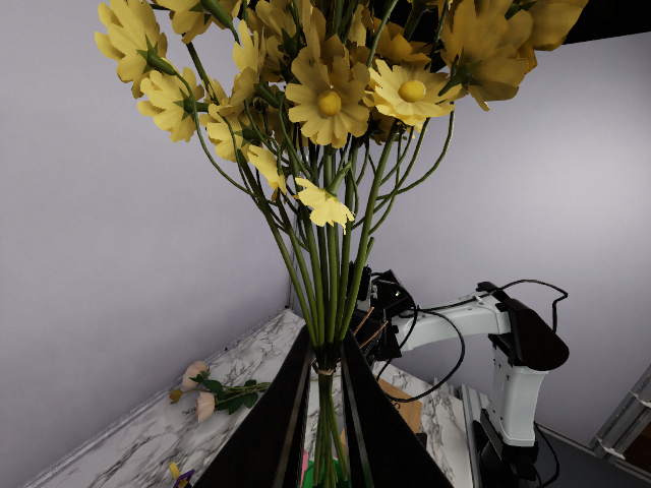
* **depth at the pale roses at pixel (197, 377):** 50.3 centimeters
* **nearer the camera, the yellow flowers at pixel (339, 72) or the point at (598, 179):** the yellow flowers at pixel (339, 72)
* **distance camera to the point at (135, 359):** 45.8 centimeters
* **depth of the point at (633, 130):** 39.7 centimeters
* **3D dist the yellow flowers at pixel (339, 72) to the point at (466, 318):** 40.3 centimeters
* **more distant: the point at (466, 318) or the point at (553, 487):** the point at (553, 487)
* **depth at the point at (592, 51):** 40.3 centimeters
